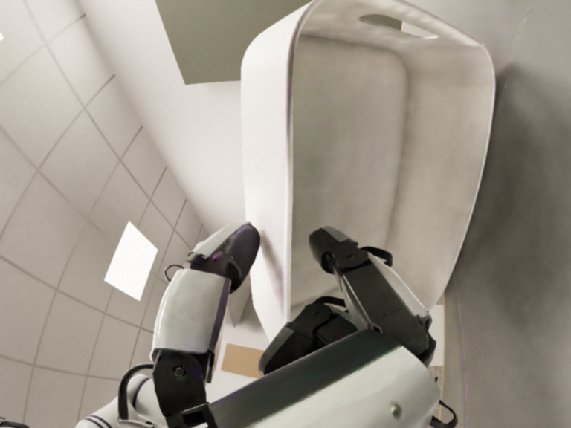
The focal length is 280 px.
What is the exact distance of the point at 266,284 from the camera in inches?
7.26

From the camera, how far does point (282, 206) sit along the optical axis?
12.9 cm

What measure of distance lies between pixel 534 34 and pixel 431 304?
282 millimetres

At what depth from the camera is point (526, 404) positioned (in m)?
0.098

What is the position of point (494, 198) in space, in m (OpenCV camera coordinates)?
(0.175, -0.013, 0.192)

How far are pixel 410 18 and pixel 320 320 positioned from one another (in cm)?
17.6

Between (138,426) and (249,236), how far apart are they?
110 millimetres

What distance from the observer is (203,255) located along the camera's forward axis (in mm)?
128

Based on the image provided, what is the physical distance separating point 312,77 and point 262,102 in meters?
0.087

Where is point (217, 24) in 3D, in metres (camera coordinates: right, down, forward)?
(-0.394, -1.101, 1.356)

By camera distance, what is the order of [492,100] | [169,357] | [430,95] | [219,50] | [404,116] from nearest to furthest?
[169,357] → [492,100] → [430,95] → [404,116] → [219,50]

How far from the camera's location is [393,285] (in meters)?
0.112

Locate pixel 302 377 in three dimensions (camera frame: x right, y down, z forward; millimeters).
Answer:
(5, 48, 74)

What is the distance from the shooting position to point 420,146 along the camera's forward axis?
0.261 m

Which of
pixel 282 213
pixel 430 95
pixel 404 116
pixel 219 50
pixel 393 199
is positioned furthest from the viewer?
pixel 219 50

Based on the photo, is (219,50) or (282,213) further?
(219,50)

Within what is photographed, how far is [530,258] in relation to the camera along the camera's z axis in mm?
136

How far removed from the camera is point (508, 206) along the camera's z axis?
17.1 cm

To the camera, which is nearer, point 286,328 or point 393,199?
point 286,328

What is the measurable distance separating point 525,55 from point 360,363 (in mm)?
226

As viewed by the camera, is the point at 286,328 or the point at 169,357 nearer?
the point at 169,357

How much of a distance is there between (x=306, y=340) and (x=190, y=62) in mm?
1921

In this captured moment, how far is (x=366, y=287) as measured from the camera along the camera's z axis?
11.5 cm
